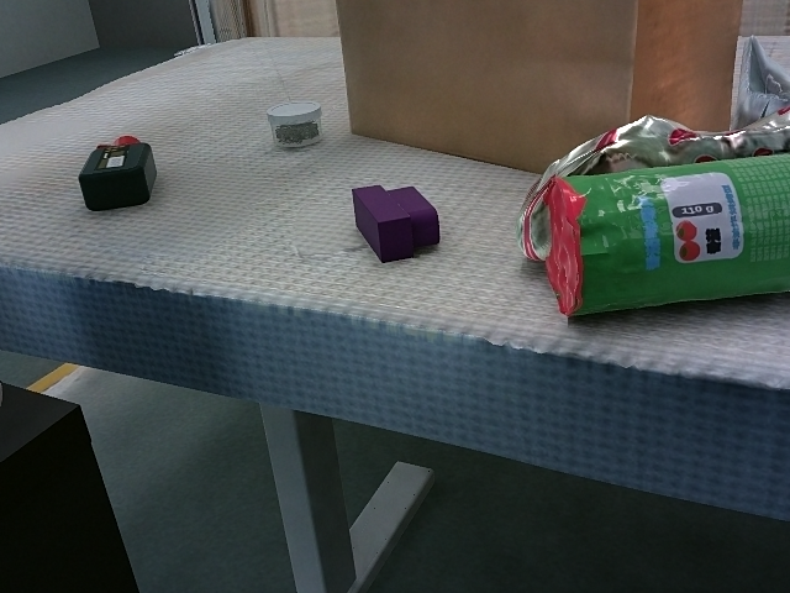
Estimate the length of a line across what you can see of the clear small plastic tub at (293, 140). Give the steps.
Actual size ≈ 4.3 cm
Opposite edges: (272, 136), (322, 130)
Size in the image = √((322 − 272)² + (136 − 130)²) = 50 px
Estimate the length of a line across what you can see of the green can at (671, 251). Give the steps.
Actual size ≈ 6.5 cm
Opposite edges: (663, 166), (677, 301)
Size in the image = √((677 − 663)² + (301 − 166)²) = 136 px
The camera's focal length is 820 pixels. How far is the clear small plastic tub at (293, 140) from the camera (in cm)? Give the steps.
Distance from the camera = focal length × actual size / size in the image = 820 × 4.3 / 50 = 70.5 cm
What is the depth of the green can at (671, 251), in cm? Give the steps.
Distance from the camera = focal length × actual size / size in the image = 820 × 6.5 / 136 = 39.2 cm
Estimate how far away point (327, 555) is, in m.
1.087
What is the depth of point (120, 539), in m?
0.407
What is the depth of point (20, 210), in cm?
63.1
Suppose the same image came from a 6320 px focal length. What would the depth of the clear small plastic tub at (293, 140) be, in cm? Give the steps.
Distance from the camera = focal length × actual size / size in the image = 6320 × 4.3 / 50 = 543.5 cm
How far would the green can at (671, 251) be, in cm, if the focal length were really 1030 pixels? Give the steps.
Distance from the camera = focal length × actual size / size in the image = 1030 × 6.5 / 136 = 49.2 cm
